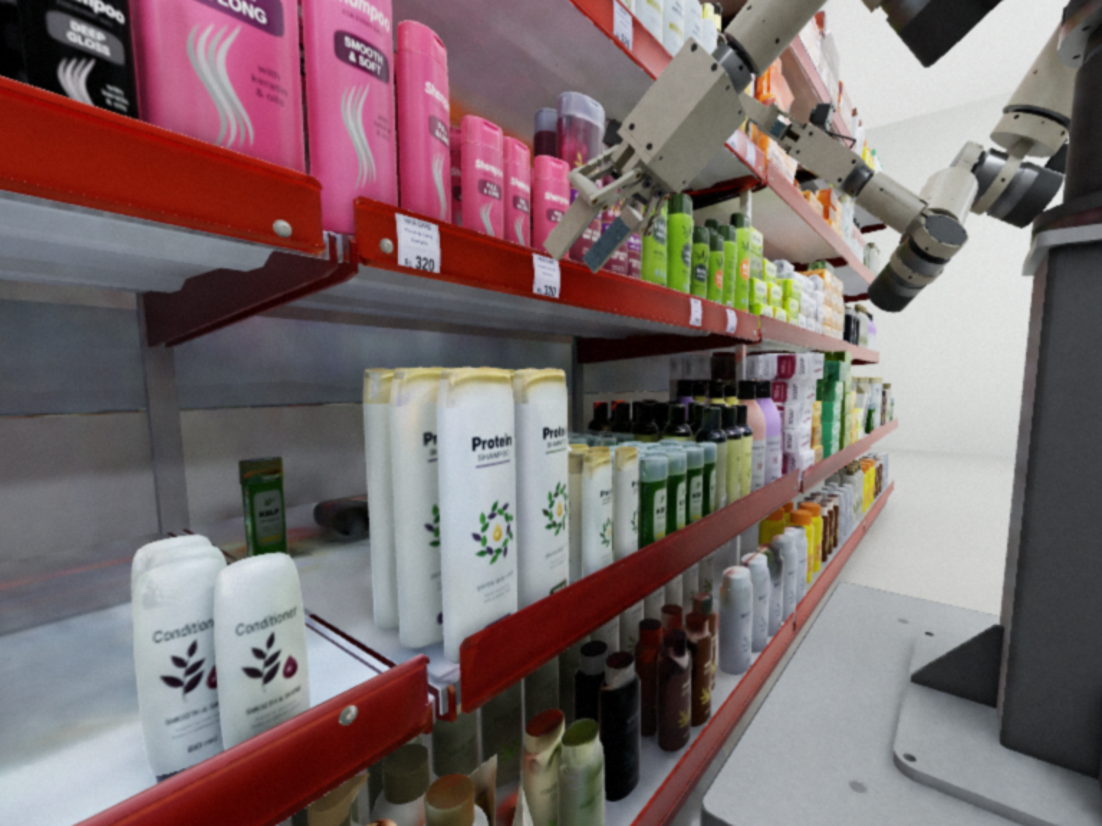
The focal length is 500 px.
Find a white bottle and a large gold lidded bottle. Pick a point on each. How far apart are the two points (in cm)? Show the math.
White bottle: pixel (256, 670), depth ≈ 26.0 cm
Large gold lidded bottle: pixel (476, 581), depth ≈ 36.2 cm
Offset in the image plane ≈ 9.0 cm
Depth offset = 36.2 - 26.0 = 10.2 cm
Distance = √(offset in the image plane² + depth offset²) = √(9.0² + 10.2²) = 13.6 cm
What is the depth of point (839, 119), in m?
1.48
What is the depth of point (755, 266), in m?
1.10
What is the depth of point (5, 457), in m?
0.56
